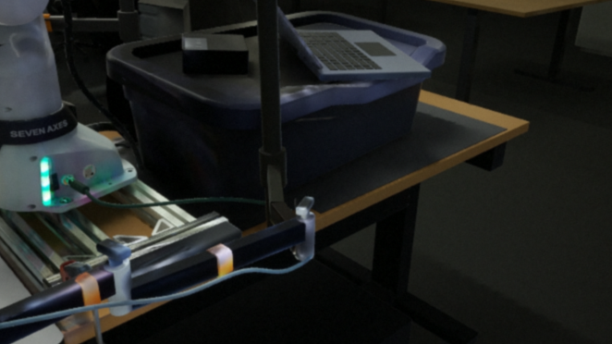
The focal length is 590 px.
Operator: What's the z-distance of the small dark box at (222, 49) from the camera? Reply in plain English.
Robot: The small dark box at (222, 49) sits about 105.2 cm away.
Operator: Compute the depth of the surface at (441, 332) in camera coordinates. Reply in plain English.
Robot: The surface at (441, 332) sits about 170.9 cm away.
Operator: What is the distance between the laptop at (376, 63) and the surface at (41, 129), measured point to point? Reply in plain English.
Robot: Looks like 61.4 cm.
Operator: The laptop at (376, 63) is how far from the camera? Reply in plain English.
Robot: Depth: 115.3 cm.
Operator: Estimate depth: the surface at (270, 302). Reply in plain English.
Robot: Somewhere near 161.8 cm.
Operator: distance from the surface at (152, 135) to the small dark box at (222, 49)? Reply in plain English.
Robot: Just about 20.6 cm.
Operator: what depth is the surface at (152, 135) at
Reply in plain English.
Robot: It's roughly 109.5 cm from the lens.
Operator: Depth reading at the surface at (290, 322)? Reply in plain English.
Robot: It's 154.7 cm away.
